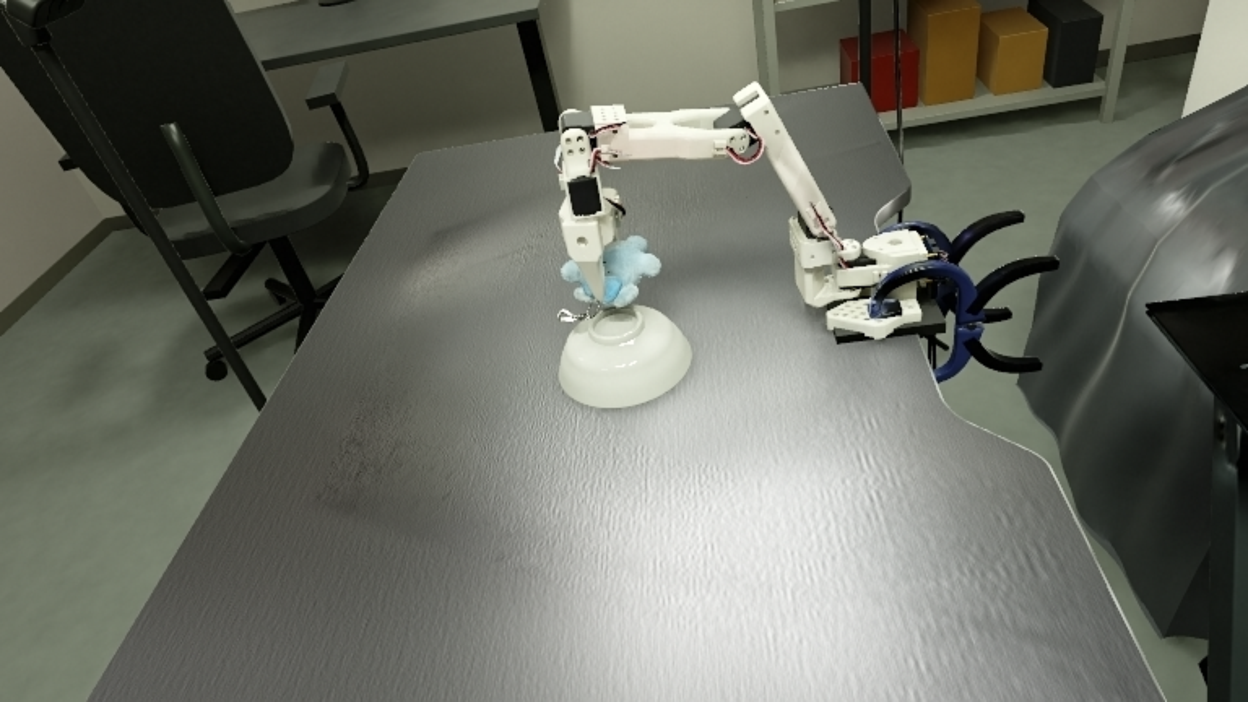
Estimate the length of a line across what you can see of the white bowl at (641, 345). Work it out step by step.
Physical size: about 13.0 cm
Opposite edges: (561, 356), (691, 356)
Apparent size = 691 - 561 = 130 px
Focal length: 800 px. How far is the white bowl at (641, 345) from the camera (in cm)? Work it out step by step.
Distance from the camera = focal length * physical size / apparent size = 800 * 13.0 / 130 = 80.0 cm
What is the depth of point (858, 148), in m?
1.096
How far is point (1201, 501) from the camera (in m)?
1.102
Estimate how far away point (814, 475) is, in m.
0.658
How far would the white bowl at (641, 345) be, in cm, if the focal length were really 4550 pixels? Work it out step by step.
Distance from the camera = focal length * physical size / apparent size = 4550 * 13.0 / 130 = 455.0 cm
